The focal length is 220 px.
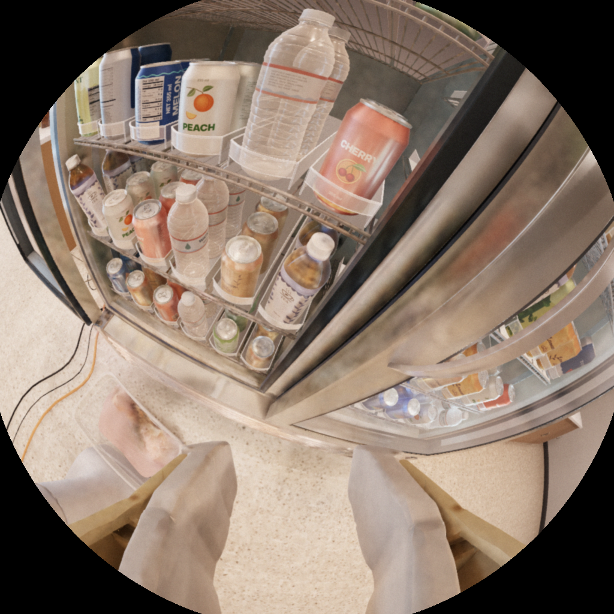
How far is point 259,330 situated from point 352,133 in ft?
1.54

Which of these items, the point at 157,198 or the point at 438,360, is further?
the point at 157,198

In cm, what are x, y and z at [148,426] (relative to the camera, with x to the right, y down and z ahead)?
(-65.9, 49.7, 67.2)

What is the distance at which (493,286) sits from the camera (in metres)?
0.11

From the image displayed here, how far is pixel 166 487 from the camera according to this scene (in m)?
0.03

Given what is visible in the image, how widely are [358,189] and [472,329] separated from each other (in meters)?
0.16

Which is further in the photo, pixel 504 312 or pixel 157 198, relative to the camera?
pixel 157 198

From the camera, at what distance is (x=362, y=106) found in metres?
0.13

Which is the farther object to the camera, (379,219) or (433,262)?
(379,219)

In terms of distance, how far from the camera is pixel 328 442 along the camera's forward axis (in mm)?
687

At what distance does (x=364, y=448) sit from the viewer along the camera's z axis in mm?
62

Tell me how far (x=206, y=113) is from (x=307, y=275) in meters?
0.23

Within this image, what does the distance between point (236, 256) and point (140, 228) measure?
0.612 feet

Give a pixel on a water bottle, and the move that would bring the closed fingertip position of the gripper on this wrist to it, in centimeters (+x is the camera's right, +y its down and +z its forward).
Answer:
[274,135], offset (-2.5, -22.4, 9.4)

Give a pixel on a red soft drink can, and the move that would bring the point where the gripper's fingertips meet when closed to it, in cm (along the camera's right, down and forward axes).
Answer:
(363,152), offset (5.5, -19.6, 8.5)

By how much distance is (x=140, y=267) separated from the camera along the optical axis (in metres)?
0.54

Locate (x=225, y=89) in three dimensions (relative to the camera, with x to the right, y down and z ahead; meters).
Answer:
(-0.084, -0.224, 0.141)

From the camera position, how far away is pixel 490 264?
104 mm

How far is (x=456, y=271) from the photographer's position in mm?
137

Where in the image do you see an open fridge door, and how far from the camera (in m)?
(81, 300), 0.427 m
